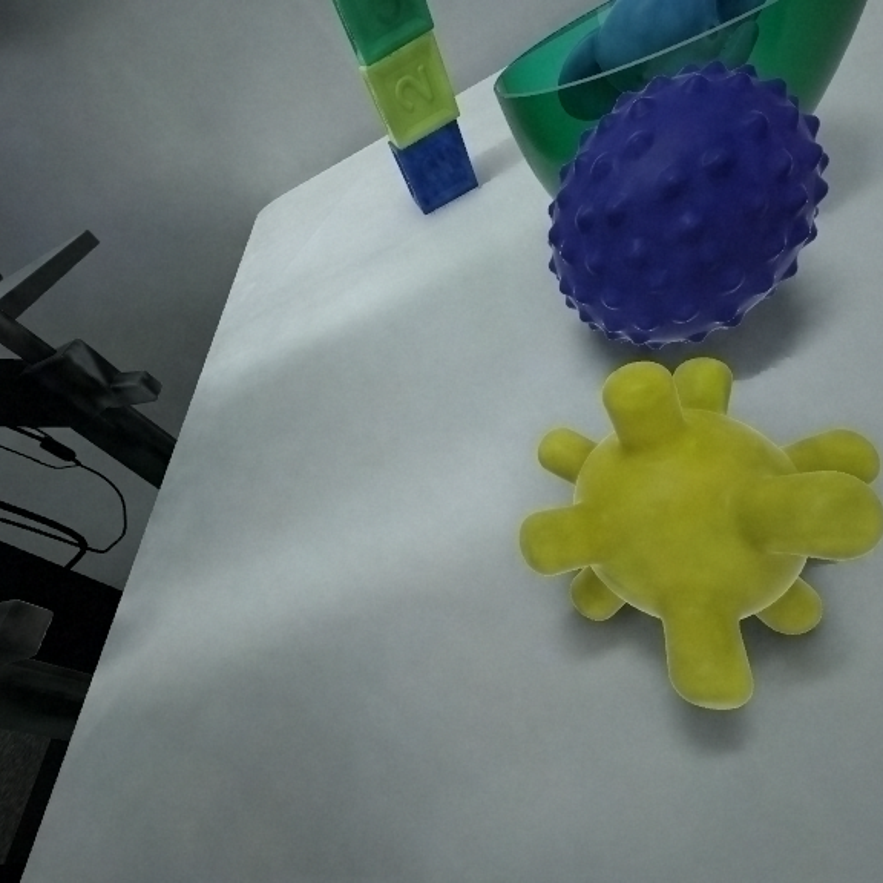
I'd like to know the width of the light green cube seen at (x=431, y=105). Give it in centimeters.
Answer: 6.0 centimetres
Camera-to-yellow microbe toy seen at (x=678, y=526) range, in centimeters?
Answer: Maybe 7.9 centimetres.
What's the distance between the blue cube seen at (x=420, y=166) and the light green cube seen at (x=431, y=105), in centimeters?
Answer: Just about 4.2 centimetres.
